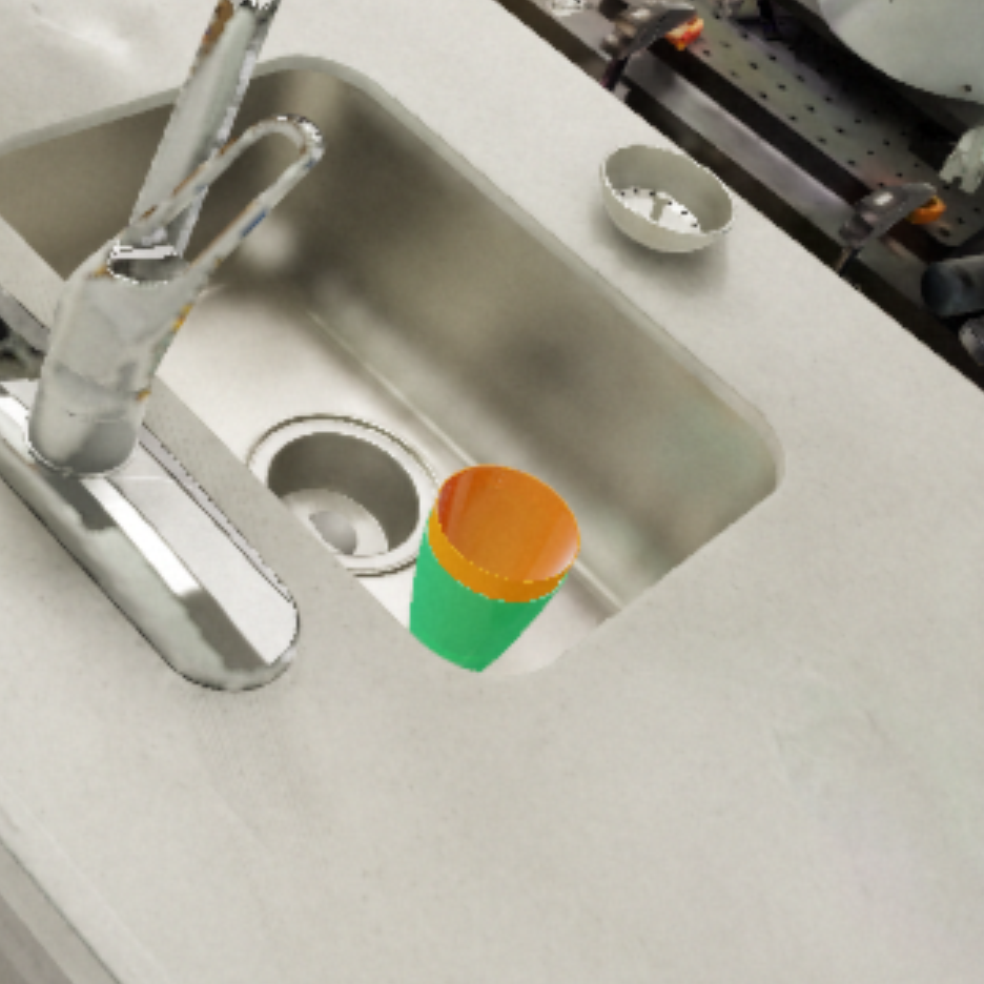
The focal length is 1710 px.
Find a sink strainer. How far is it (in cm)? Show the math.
Pixel: (673, 209)
Edges: (599, 167), (728, 231)
Span in pixels = √((728 - 599)² + (231 - 167)²) = 144 px
Real span ≈ 8.1 cm
Depth = focal length · real span / span in pixels = 1710 · 8.1 / 144 = 96.2 cm
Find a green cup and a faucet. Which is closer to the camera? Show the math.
Green cup: at (477, 626), depth ≈ 85.8 cm
Faucet: at (20, 392), depth ≈ 71.2 cm
Comparison: 71.2 < 85.8
Closer to the camera: faucet
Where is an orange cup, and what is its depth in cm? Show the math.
Pixel: (493, 531)
Edges: (438, 490), (563, 574)
Span in pixels = √((563 - 438)² + (574 - 490)²) = 151 px
Real span ≈ 7.8 cm
Depth = focal length · real span / span in pixels = 1710 · 7.8 / 151 = 88.3 cm
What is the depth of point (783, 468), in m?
0.877
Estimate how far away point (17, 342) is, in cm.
73.5
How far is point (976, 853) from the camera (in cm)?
73.0
